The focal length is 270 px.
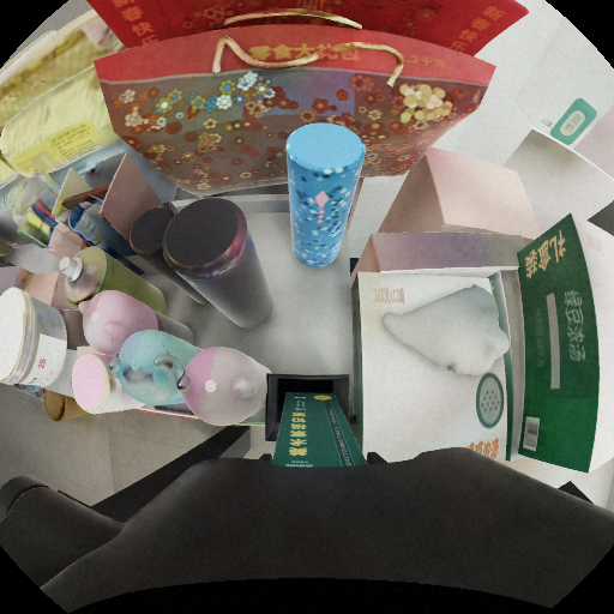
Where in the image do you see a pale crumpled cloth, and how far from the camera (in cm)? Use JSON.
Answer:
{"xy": [467, 338], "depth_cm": 26.4}

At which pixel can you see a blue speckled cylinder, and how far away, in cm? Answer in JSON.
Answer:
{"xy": [326, 193], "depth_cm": 20.6}

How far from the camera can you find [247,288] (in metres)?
0.216

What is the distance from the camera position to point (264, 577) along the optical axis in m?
0.009

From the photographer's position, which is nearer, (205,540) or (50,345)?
(205,540)

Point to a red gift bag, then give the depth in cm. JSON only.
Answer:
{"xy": [169, 78], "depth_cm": 15.9}

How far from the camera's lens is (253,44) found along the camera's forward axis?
15.2 centimetres

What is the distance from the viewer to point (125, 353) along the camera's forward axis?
162 mm

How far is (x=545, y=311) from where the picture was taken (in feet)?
0.797

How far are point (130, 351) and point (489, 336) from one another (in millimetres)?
356

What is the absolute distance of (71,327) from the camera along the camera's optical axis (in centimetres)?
25.9

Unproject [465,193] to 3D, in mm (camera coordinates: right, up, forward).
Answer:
(264, 189, 364)

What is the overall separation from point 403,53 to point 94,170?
37.9 centimetres

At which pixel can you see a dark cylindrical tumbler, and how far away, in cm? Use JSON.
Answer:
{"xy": [245, 295], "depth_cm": 22.4}

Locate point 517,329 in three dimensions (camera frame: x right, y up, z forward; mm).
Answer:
(291, -31, 290)

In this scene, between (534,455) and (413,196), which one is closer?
(534,455)

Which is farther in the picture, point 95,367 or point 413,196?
point 413,196

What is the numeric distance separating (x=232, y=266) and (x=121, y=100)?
0.208m

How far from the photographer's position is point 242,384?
156 mm

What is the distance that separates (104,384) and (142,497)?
22.24 inches

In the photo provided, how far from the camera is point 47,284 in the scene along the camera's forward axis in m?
0.274
